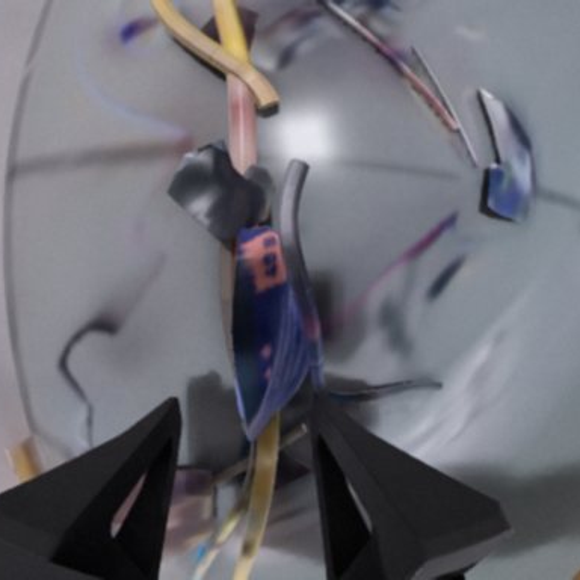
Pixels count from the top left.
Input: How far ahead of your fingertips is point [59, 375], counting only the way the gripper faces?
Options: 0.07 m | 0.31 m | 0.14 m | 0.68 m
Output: 0.07 m
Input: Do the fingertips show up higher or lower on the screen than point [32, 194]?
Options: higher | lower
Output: lower
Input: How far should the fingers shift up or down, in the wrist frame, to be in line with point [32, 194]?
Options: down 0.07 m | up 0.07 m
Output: up 0.07 m
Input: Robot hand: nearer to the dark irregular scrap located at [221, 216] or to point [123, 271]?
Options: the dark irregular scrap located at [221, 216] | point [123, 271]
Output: the dark irregular scrap located at [221, 216]
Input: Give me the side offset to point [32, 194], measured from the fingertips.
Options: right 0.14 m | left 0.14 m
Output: left 0.14 m
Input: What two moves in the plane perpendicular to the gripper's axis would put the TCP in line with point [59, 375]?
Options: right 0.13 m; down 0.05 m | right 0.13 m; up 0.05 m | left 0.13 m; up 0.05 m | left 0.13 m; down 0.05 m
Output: left 0.13 m; down 0.05 m
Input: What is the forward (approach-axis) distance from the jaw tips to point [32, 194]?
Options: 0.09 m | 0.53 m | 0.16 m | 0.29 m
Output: 0.09 m
